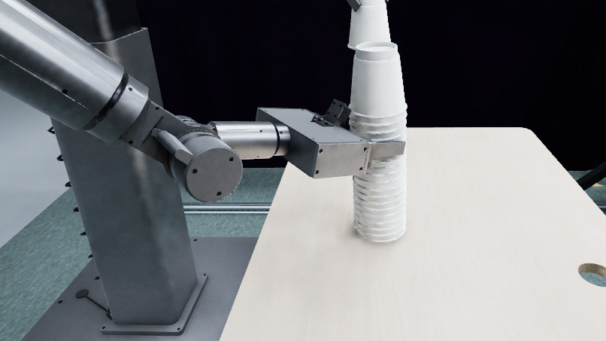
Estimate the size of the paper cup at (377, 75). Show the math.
Real size ≈ 11.8 cm
Edges: (377, 41), (377, 118)
Size in pixels = 118 - 41 = 77 px
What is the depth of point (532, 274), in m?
0.62
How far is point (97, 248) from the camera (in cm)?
88.3
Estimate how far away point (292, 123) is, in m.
0.57
